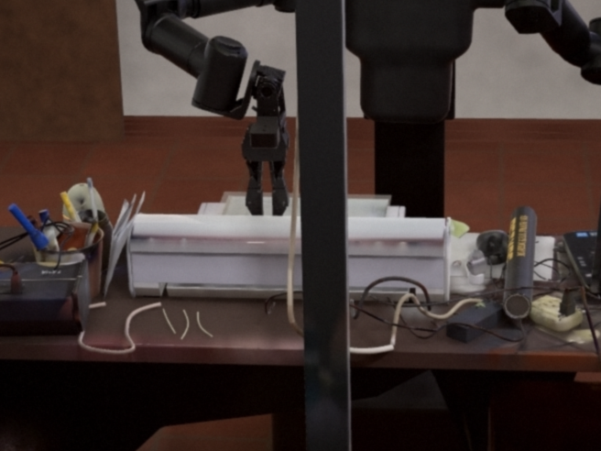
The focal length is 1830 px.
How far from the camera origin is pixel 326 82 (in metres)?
2.792

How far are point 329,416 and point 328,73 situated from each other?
0.599 m

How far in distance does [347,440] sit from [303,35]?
707 millimetres

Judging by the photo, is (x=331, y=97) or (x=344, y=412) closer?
(x=331, y=97)

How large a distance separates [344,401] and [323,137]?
466mm

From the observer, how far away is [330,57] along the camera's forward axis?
109.26 inches

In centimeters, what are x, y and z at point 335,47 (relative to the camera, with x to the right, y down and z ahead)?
(5.3, -27.0, 276.8)

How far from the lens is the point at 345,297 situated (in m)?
2.939

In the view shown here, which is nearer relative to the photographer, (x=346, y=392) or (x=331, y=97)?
(x=331, y=97)

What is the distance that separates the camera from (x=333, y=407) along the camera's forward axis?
9.912 feet

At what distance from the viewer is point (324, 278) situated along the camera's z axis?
292.7cm

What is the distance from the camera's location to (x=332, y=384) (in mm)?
3004

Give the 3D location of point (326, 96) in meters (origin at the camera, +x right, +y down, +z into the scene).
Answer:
(0.040, -0.197, 2.801)

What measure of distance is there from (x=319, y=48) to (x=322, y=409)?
62.6 centimetres

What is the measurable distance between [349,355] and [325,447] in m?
0.162

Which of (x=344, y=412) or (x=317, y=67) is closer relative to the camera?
(x=317, y=67)

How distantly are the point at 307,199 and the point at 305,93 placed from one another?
0.581 feet

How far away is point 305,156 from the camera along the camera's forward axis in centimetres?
284.4

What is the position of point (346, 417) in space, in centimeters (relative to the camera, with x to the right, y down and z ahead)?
(7.7, 31.7, 302.7)

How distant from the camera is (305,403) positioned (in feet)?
9.925

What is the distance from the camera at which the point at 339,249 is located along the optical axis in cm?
290.4
